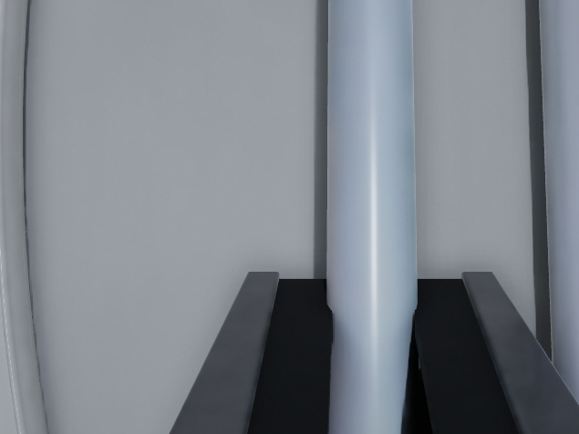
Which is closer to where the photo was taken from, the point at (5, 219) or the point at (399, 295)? the point at (399, 295)
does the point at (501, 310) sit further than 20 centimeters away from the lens no
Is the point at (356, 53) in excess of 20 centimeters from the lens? no
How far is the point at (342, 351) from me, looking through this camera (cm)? 9.7 centimeters
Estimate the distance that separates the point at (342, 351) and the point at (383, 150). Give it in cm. 2.6 centimeters
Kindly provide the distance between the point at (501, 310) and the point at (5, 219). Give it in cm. 7.7 centimeters
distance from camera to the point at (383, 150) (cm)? 10.1 centimeters
